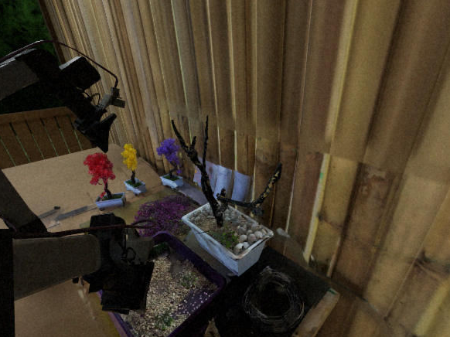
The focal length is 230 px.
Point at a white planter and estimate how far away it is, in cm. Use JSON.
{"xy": [233, 263], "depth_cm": 60.0}
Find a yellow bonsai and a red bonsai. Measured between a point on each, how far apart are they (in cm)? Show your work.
Yellow bonsai: pixel (130, 185), depth ~ 102.9 cm
Red bonsai: pixel (102, 168), depth ~ 87.3 cm
Gap in the image plane ~ 6.8 cm
Depth gap = 102.9 - 87.3 = 15.6 cm
Total distance = sqrt(gap in the image plane**2 + depth gap**2) = sqrt(6.8**2 + 15.6**2) = 17.0 cm
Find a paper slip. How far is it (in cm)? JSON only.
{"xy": [240, 195], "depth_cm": 86.4}
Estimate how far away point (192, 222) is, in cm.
68.3
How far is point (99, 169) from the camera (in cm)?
86.0
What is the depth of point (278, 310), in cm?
55.2
